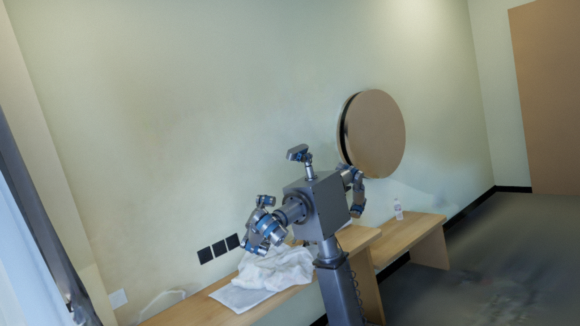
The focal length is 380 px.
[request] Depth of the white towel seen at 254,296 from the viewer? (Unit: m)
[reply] Maybe 2.07 m.
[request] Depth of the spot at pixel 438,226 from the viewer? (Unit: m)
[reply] Maybe 3.15 m.
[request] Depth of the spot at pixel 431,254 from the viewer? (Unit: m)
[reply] Maybe 3.38 m.
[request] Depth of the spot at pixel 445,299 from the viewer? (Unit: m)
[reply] Maybe 2.92 m.
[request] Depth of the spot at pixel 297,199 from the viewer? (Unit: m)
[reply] Maybe 1.79 m.
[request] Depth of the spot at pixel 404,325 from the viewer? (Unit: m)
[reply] Maybe 2.74 m.
